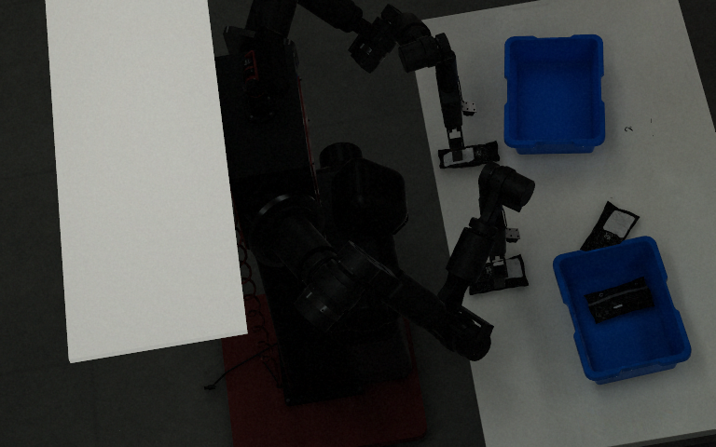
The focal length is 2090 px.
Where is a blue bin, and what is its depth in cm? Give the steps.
Location: (542, 107)
Edge pixels: (507, 94), (601, 94)
Size in pixels = 601 - 507 = 94 px
Real size: about 21.5 cm
Distance = focal length * real size / size in pixels = 2090 * 21.5 / 94 = 478.0 cm
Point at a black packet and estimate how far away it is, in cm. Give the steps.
Location: (640, 299)
Edge pixels: (589, 310), (650, 290)
Size in pixels = sqrt((650 - 589)^2 + (310 - 290)^2) = 64 px
Real size: about 14.0 cm
Distance = focal length * real size / size in pixels = 2090 * 14.0 / 64 = 457.2 cm
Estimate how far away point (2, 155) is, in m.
5.64
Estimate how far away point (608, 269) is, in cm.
457.7
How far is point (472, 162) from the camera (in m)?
4.76
